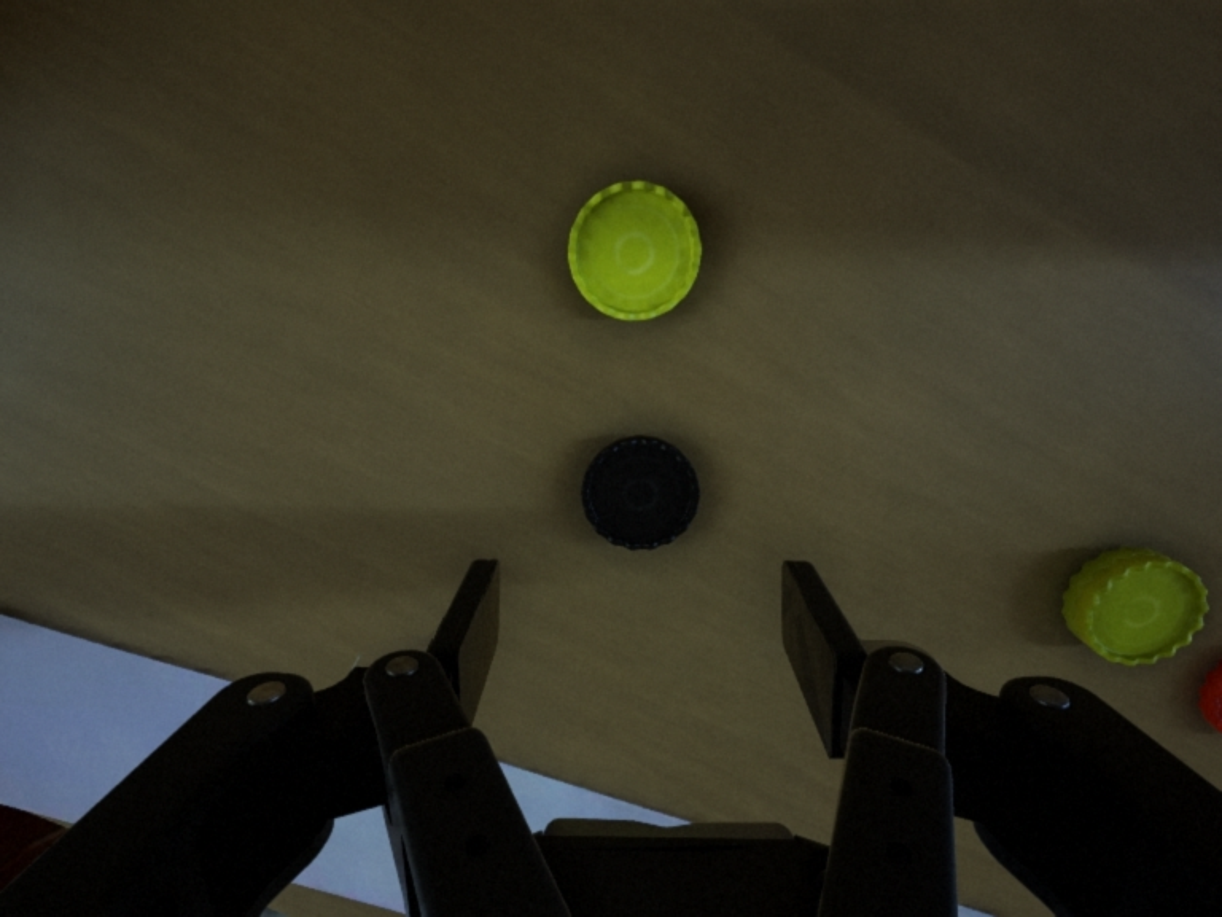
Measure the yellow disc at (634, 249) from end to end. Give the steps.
Actual size: about 3.2 cm
Endpoints: (634, 181), (634, 319)
Size in pixels = 319 - 181 = 138 px
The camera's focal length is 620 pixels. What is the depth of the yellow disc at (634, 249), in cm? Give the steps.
Depth = focal length * actual size / size in pixels = 620 * 3.2 / 138 = 14.4 cm
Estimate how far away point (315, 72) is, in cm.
14.4
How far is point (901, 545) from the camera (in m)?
0.176
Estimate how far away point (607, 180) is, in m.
0.150
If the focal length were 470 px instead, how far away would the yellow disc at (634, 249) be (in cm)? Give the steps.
Depth = focal length * actual size / size in pixels = 470 * 3.2 / 138 = 10.9 cm
